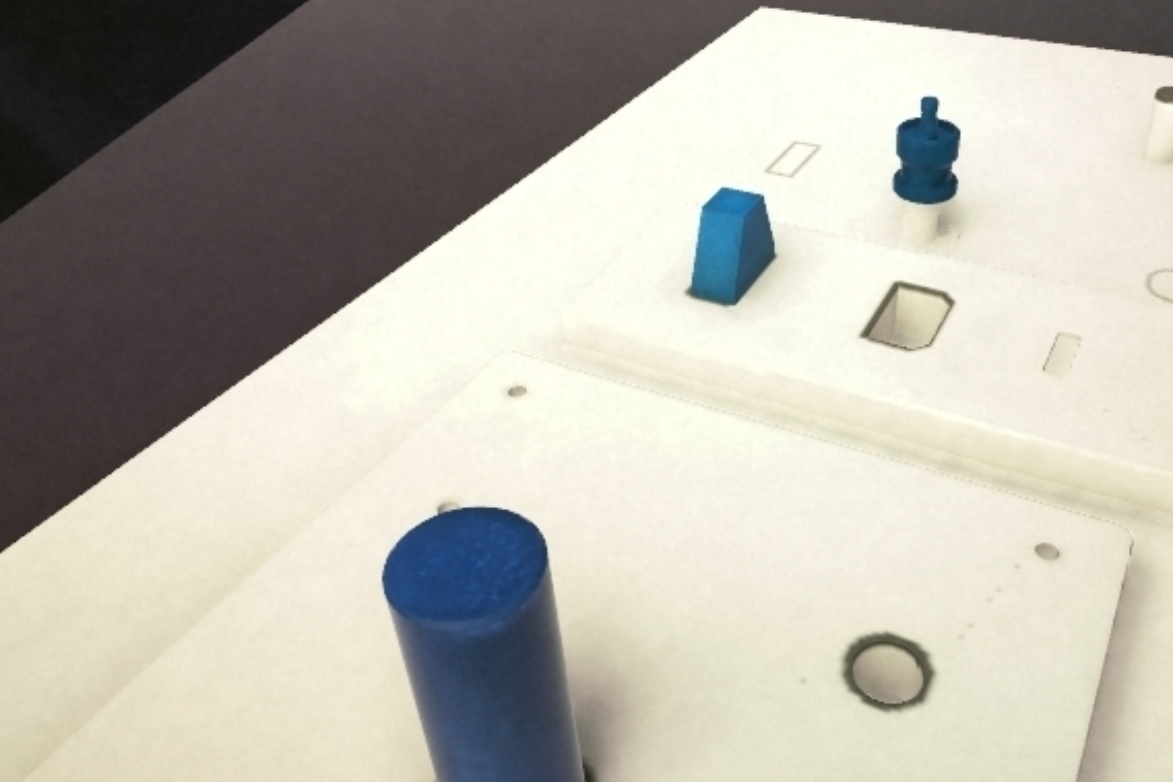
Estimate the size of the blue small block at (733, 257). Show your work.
True size ≈ 2.2 cm
Endpoints: (727, 302), (743, 192)
Size in pixels = sqrt((743 - 727)^2 + (302 - 192)^2) = 111 px
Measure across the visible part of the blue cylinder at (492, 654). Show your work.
True size ≈ 1.5 cm
Endpoints: (405, 668), (561, 643)
Size in pixels = sqrt((561 - 405)^2 + (668 - 643)^2) = 158 px
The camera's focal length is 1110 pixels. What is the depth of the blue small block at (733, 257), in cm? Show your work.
Distance from the camera = focal length * true size / size in pixels = 1110 * 2.2 / 111 = 22.0 cm
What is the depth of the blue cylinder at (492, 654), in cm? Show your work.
Distance from the camera = focal length * true size / size in pixels = 1110 * 1.5 / 158 = 10.5 cm
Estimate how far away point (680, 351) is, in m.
0.204
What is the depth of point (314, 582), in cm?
15.6
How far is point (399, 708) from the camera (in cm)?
13.7
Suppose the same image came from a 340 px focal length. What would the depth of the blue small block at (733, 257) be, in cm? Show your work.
Distance from the camera = focal length * true size / size in pixels = 340 * 2.2 / 111 = 6.7 cm
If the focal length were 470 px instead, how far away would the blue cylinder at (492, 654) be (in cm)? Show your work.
Distance from the camera = focal length * true size / size in pixels = 470 * 1.5 / 158 = 4.5 cm
